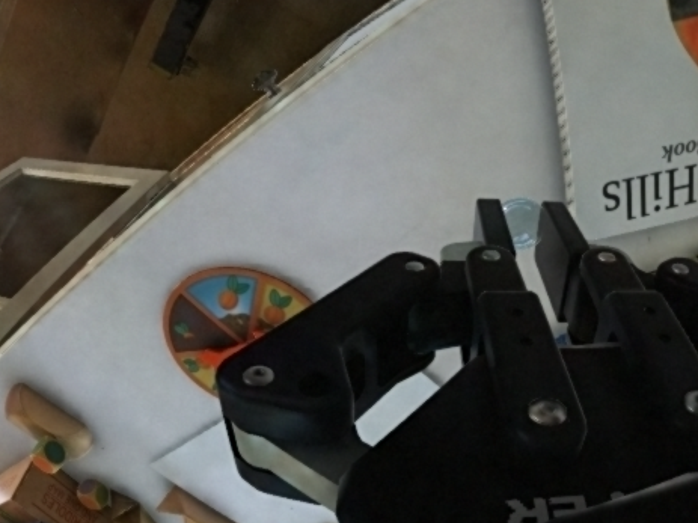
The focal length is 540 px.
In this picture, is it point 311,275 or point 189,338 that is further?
point 189,338

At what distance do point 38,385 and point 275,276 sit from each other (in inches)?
8.57

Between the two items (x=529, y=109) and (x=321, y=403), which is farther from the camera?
(x=529, y=109)

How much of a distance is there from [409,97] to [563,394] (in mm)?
161

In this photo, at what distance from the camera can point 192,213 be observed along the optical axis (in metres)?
0.251

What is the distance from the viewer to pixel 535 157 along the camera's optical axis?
0.218 meters

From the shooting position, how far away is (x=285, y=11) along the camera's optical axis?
3.903 feet

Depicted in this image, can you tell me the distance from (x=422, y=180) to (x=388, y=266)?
11.7 cm

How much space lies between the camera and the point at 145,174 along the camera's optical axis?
1.308 m

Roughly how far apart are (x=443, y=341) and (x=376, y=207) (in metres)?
0.121

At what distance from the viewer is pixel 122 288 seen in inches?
11.04

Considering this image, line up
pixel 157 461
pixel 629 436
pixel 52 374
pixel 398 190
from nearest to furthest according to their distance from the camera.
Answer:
1. pixel 629 436
2. pixel 398 190
3. pixel 52 374
4. pixel 157 461

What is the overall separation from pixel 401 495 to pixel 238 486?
1.068 feet

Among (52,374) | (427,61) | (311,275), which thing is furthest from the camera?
(52,374)

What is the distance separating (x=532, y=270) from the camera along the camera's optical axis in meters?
0.247

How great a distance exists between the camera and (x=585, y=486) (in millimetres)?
67

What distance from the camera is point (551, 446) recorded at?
6.8cm

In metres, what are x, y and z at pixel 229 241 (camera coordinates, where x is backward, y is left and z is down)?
(-0.256, 0.057, -0.008)

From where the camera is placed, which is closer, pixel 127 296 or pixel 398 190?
pixel 398 190

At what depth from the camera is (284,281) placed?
0.264m

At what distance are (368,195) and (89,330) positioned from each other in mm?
192

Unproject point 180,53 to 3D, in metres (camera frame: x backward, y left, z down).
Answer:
(-1.119, 0.393, -0.454)

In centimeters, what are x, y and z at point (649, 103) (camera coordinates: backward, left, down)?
(-18.5, -11.9, -6.0)
